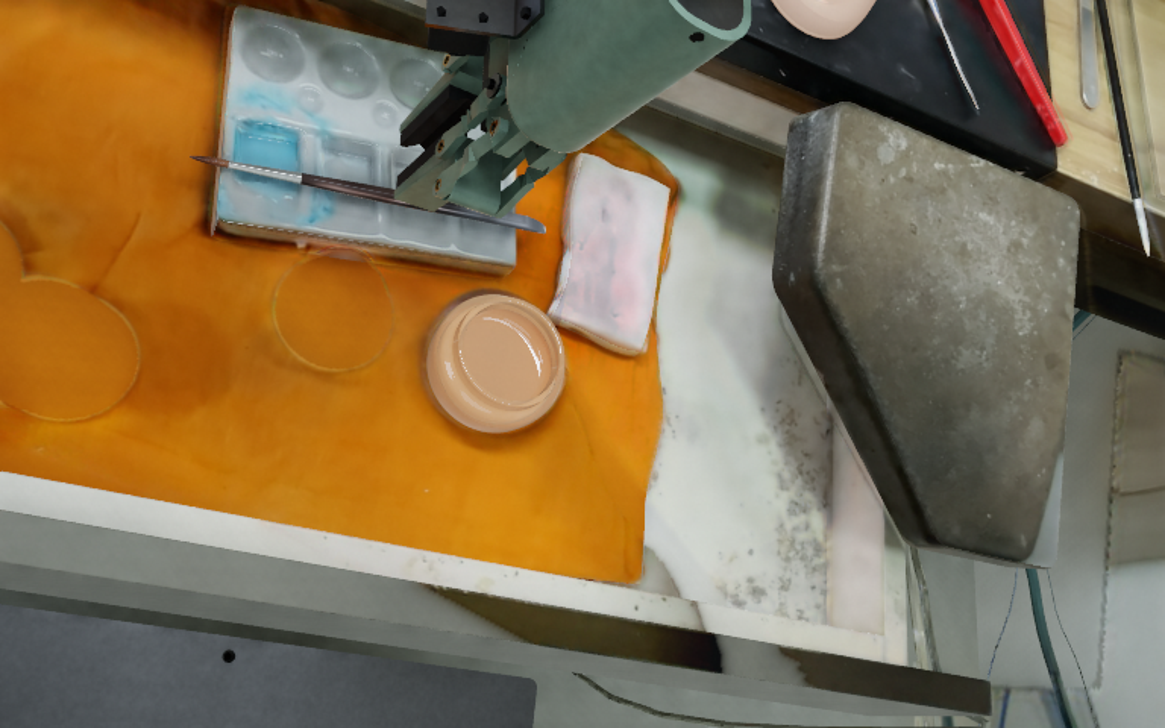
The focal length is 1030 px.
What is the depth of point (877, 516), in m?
0.628
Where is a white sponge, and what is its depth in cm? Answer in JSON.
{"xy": [609, 194], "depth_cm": 64.6}
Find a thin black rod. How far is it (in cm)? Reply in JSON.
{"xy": [1100, 5], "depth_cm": 65.4}
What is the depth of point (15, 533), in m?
0.391
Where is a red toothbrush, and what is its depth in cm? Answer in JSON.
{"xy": [1014, 44], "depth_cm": 58.8}
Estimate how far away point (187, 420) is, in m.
0.503
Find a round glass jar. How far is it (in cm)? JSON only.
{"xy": [514, 360], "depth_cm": 58.4}
